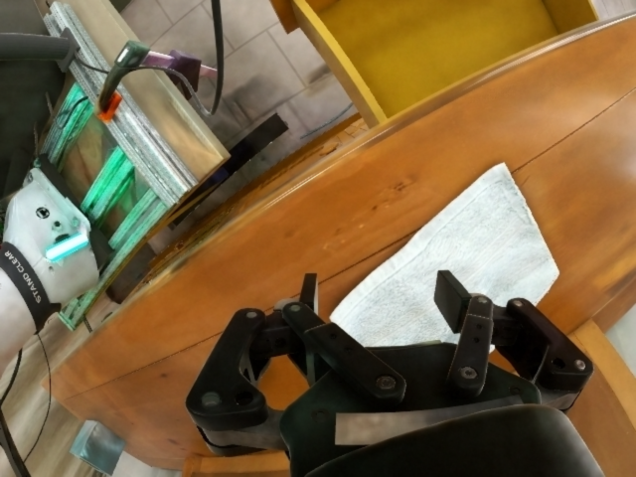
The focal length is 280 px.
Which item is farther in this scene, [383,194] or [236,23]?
[236,23]

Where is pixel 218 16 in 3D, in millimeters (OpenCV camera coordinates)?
(-39, -86, 79)

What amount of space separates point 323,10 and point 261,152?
2.437 ft

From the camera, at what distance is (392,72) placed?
1.218 feet

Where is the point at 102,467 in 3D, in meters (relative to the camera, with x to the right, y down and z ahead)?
(-0.587, 0.625, 0.403)

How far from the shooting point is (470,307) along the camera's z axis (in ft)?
0.355

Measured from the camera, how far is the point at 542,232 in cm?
21.6

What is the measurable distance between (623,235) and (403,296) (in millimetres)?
345

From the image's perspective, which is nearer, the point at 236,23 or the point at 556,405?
the point at 556,405

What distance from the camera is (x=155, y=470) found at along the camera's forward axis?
0.635m

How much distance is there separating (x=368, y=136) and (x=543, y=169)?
16.9cm

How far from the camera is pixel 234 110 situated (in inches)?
37.99

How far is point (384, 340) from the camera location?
26.6cm

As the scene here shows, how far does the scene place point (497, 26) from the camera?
0.313 meters

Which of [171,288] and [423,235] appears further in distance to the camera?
[171,288]

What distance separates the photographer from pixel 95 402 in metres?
0.422

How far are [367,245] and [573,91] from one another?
0.839 ft

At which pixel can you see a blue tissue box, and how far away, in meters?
(99, 450), 0.430 meters
